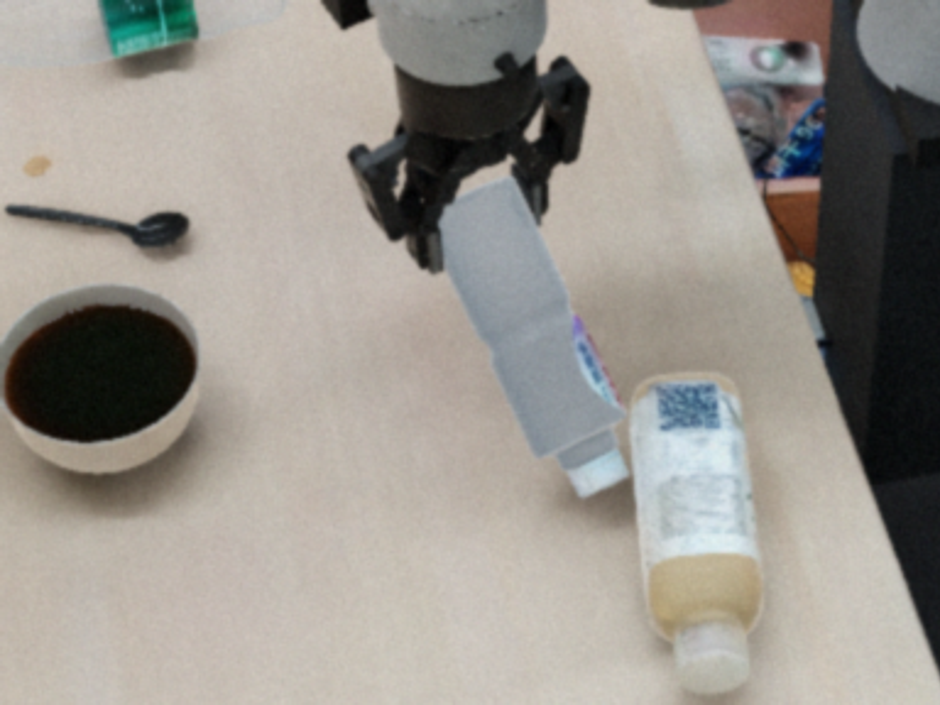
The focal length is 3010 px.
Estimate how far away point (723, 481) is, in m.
1.621
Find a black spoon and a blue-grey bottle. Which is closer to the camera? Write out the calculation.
Black spoon: at (157, 226), depth ≈ 181.7 cm
Blue-grey bottle: at (520, 341), depth ≈ 164.5 cm
Compare the depths: 164.5 < 181.7
Answer: blue-grey bottle
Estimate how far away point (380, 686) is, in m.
1.614
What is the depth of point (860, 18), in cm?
189.5
